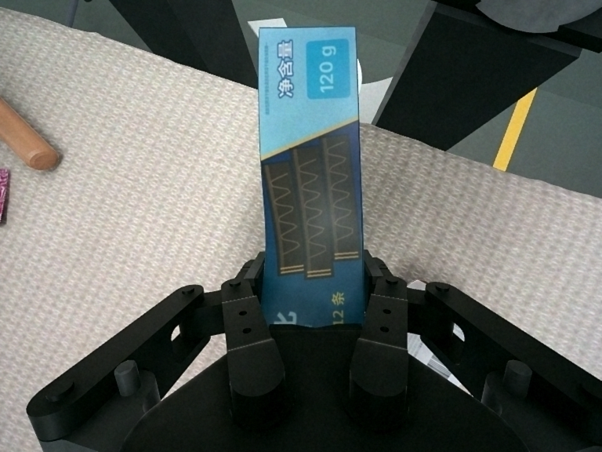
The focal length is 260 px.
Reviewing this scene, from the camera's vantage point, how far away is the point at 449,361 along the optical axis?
93 mm

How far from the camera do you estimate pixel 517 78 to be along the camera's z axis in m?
0.283

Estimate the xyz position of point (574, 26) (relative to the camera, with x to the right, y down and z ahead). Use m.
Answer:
(0.244, -0.177, 0.229)

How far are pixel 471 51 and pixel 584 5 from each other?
0.081 metres

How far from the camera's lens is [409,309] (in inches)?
4.07

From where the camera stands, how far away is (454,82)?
322 millimetres

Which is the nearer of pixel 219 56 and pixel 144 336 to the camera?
pixel 144 336

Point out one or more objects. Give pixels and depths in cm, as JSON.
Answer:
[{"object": "blue cookie box", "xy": [317, 286], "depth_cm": 12.1}, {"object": "light brown rod", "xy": [35, 156], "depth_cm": 23.5}]

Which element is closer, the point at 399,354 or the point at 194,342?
the point at 399,354

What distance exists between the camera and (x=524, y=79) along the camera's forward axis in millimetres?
282

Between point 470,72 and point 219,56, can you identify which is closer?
point 470,72

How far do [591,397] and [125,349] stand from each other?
0.380 feet

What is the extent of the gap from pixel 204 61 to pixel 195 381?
1.965 feet

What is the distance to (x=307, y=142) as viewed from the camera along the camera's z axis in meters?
0.125

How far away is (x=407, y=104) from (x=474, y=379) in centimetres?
40.9

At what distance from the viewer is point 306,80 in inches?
4.96

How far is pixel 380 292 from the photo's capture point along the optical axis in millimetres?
101

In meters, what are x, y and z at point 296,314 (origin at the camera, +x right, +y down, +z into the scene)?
(-0.002, 0.041, 0.121)
